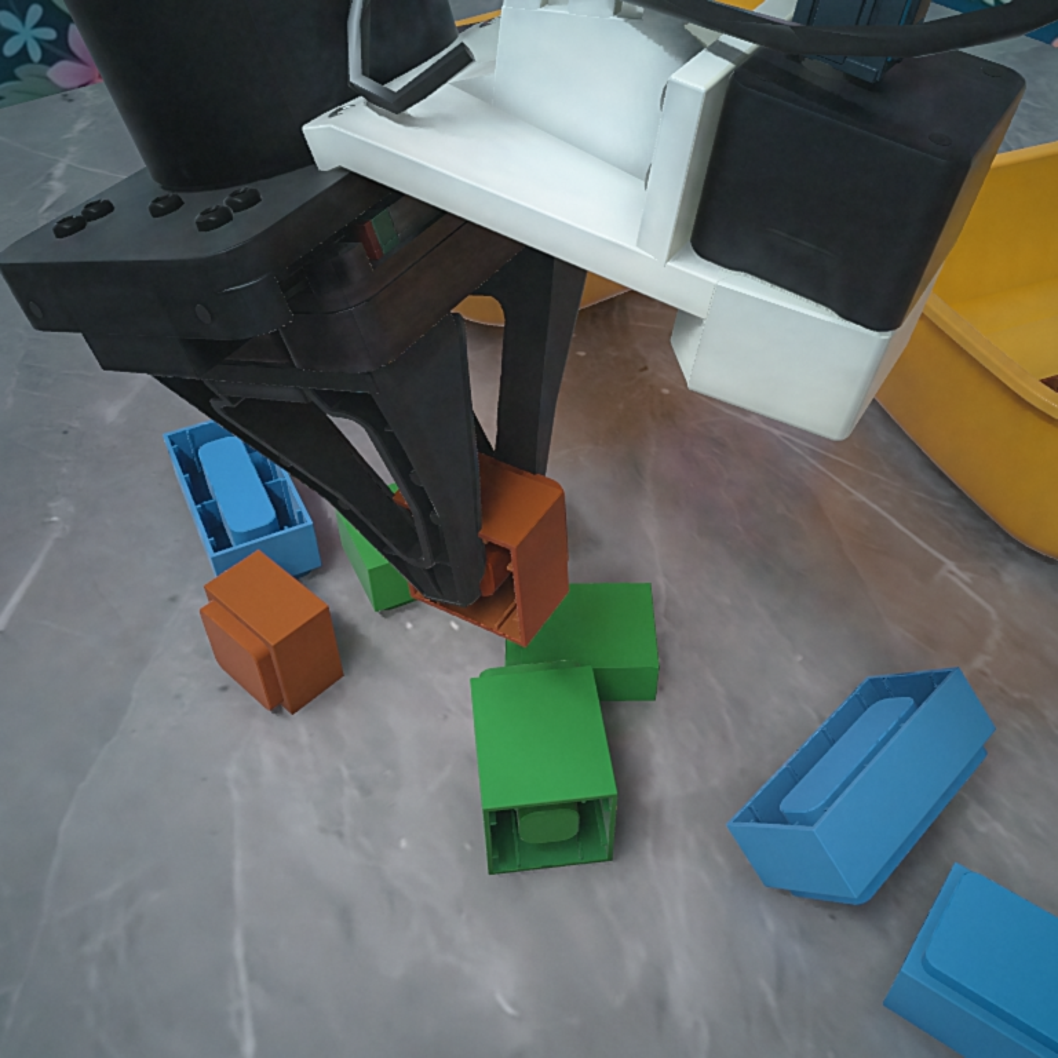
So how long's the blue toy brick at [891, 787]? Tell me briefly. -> I make the blue toy brick at [891, 787] about 7 centimeters.
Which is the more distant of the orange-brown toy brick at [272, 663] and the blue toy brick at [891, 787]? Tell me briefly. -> The orange-brown toy brick sits farther back.
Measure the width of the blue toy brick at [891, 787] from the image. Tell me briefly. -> Around 4 centimeters, I'd say.
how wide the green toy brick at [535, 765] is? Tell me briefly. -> 3 centimeters wide.
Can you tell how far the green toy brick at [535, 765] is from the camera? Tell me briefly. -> Maybe 26 centimeters.
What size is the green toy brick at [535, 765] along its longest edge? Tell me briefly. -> Around 5 centimeters, longest side.
